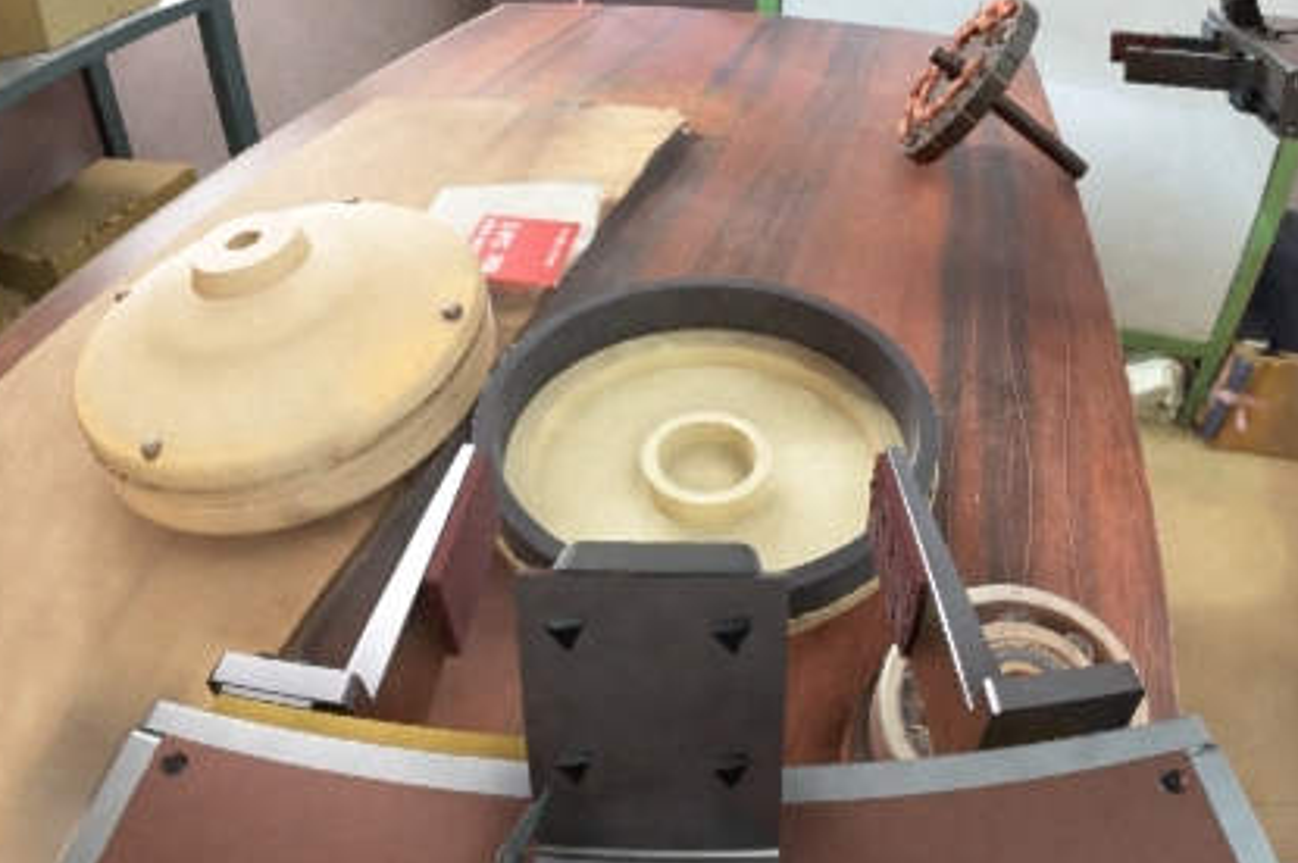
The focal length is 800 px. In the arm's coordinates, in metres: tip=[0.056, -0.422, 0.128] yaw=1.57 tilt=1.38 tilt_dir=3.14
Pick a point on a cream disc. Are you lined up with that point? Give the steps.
Cream disc: at (329, 373)
Where the gripper would land, going straight down: (684, 588)
Offset right in the image: about -0.118 m
Offset up in the image: about 0.067 m
Image right, in the arm's axes = (cos(yaw), sin(yaw)) = (cos(1.57), sin(1.57)) = (0.001, 1.000)
Image up, in the arm's axes = (-sin(yaw), cos(yaw)) = (-1.000, 0.001)
Move = offset right * image right + offset up * image up = -0.118 * (0.001, 1.000) + 0.067 * (-1.000, 0.001) = (-0.067, -0.118) m
New position = tip + move = (0.056, -0.422) + (-0.067, -0.118) = (-0.011, -0.540) m
Length of the move = sqrt((-0.067)^2 + (-0.118)^2) = 0.136 m
Lined up (within 0.02 m)? 0.136 >= 0.02, so no
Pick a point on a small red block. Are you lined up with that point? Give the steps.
Small red block: at (517, 261)
Where the gripper would land, going straight down: (684, 588)
Offset right in the image: about -0.082 m
Offset up in the image: about 0.195 m
Image right, in the arm's axes = (cos(yaw), sin(yaw)) = (cos(1.57), sin(1.57)) = (0.001, 1.000)
Image up, in the arm's axes = (-sin(yaw), cos(yaw)) = (-1.000, 0.001)
Move = offset right * image right + offset up * image up = -0.082 * (0.001, 1.000) + 0.195 * (-1.000, 0.001) = (-0.195, -0.082) m
New position = tip + move = (0.056, -0.422) + (-0.195, -0.082) = (-0.139, -0.504) m
Length of the move = sqrt((-0.195)^2 + (-0.082)^2) = 0.212 m
Lined up (within 0.02 m)? 0.212 >= 0.02, so no
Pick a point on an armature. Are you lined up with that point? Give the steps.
Armature: at (955, 92)
Where the gripper would land, going straight down: (684, 588)
Offset right in the image: about 0.156 m
Offset up in the image: about 0.319 m
Image right, in the arm's axes = (cos(yaw), sin(yaw)) = (cos(1.57), sin(1.57)) = (0.001, 1.000)
Image up, in the arm's axes = (-sin(yaw), cos(yaw)) = (-1.000, 0.001)
Move = offset right * image right + offset up * image up = 0.156 * (0.001, 1.000) + 0.319 * (-1.000, 0.001) = (-0.319, 0.156) m
New position = tip + move = (0.056, -0.422) + (-0.319, 0.156) = (-0.263, -0.266) m
Length of the move = sqrt((-0.319)^2 + 0.156^2) = 0.355 m
Lined up (within 0.02 m)? 0.355 >= 0.02, so no
